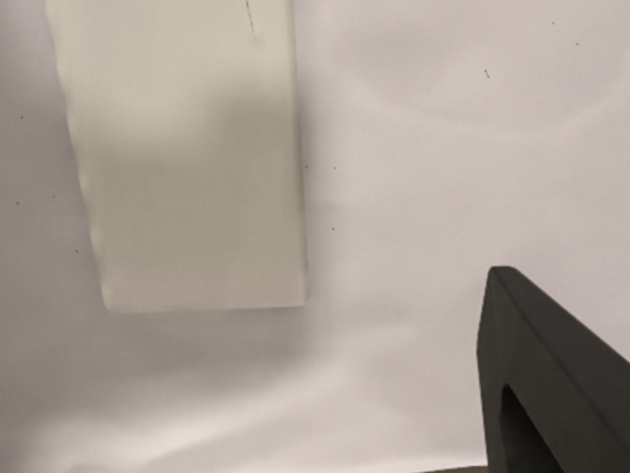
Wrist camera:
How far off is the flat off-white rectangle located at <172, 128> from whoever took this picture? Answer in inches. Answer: The flat off-white rectangle located at <172, 128> sits about 7.7 inches away.
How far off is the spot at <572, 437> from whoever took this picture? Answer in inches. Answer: Its depth is about 3.7 inches.
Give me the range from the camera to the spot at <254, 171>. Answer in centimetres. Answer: Somewhere near 20.1 centimetres.
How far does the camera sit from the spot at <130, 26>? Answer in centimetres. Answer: It's about 18.4 centimetres away.
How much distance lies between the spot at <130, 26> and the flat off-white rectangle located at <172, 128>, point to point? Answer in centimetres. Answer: Around 2.1 centimetres.
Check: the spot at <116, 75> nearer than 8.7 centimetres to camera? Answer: no
